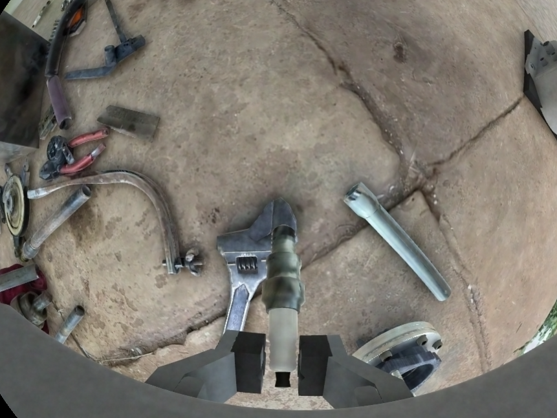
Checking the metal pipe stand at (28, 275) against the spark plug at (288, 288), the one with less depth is the spark plug.
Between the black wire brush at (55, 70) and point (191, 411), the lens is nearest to point (191, 411).
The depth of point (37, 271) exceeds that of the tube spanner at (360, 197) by 54mm.
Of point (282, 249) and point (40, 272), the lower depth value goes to point (282, 249).
